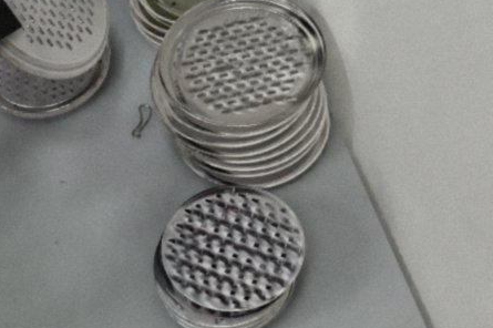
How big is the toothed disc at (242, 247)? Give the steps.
Physical size: about 11.9 cm
Endpoints: (162, 247), (304, 247)
Size in pixels = 304 - 162 = 142 px
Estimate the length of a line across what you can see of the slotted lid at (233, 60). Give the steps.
Physical size: about 15.2 cm
Endpoints: (158, 60), (326, 60)
Size in pixels = 326 - 158 = 168 px
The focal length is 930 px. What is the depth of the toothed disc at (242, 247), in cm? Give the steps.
Depth = focal length * physical size / size in pixels = 930 * 11.9 / 142 = 77.9 cm
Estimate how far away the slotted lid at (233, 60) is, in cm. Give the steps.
Depth = focal length * physical size / size in pixels = 930 * 15.2 / 168 = 84.1 cm
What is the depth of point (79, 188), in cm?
90.7
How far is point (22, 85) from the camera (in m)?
0.977
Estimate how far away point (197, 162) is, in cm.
87.3
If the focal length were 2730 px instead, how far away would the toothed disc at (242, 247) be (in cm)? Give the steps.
Depth = focal length * physical size / size in pixels = 2730 * 11.9 / 142 = 228.8 cm
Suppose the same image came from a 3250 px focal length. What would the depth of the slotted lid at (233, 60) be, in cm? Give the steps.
Depth = focal length * physical size / size in pixels = 3250 * 15.2 / 168 = 294.0 cm
